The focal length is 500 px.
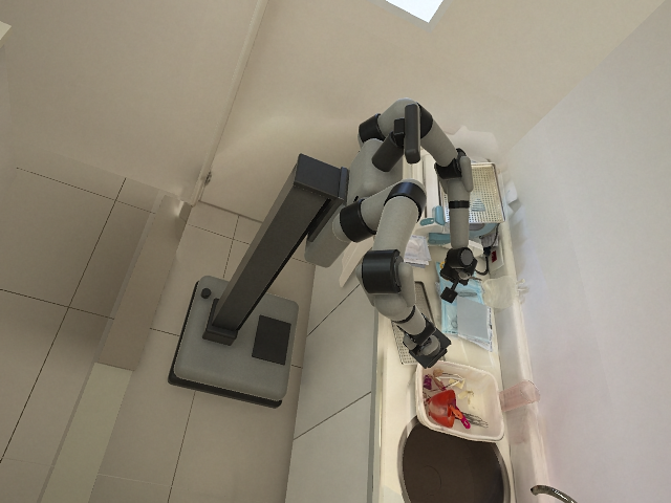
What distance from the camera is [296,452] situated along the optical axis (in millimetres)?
2020

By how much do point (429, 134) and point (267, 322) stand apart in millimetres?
1187

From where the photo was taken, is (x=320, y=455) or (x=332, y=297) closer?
(x=320, y=455)

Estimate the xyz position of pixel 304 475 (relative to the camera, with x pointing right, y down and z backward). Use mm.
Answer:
(-115, 831, -1865)

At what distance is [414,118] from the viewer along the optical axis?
3.932ft

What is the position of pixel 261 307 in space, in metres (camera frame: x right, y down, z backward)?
(-0.330, 0.250, -2.243)

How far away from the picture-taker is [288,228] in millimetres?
1461

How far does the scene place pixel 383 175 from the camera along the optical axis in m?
1.26

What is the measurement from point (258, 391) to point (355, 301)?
561mm

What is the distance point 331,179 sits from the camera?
1.35 meters

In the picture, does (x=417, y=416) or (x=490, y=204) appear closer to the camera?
(x=417, y=416)

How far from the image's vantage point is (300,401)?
2.17m

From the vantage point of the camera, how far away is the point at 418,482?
1551mm

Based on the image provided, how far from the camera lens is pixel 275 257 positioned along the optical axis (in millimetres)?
1583

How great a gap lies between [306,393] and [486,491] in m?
0.83

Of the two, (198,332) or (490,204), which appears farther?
(198,332)

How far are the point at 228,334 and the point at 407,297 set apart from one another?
1194 mm
